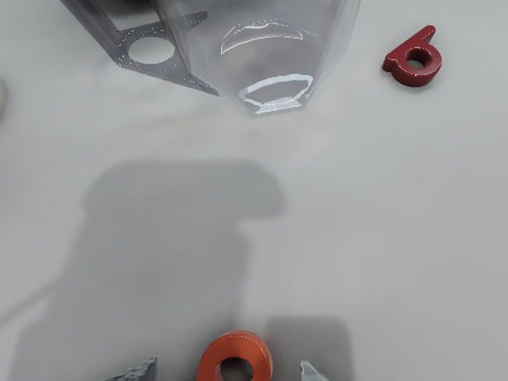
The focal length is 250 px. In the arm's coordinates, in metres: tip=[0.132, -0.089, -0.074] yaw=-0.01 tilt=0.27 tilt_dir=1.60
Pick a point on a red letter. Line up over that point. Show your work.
Red letter: at (417, 53)
Spot straight below the gripper: (237, 365)
Gap right in the image ≈ 0.081 m
Gap up in the image ≈ 0.134 m
Image right, in the arm's axes = (cos(yaw), sin(yaw)) = (cos(-0.01), sin(-0.01)) = (1.000, -0.010)
Image up, in the arm's axes = (-sin(yaw), cos(yaw)) = (0.010, 1.000)
Move = gap right · image right + gap up · image up = 0.081 · (1.000, -0.010) + 0.134 · (0.010, 1.000) = (0.082, 0.133) m
Goal = tip + move = (0.132, -0.089) + (0.082, 0.133) = (0.214, 0.044) m
Distance to move = √(0.082² + 0.133²) = 0.156 m
Lined up to begin with (within 0.02 m)? 0.156 ≥ 0.02, so no
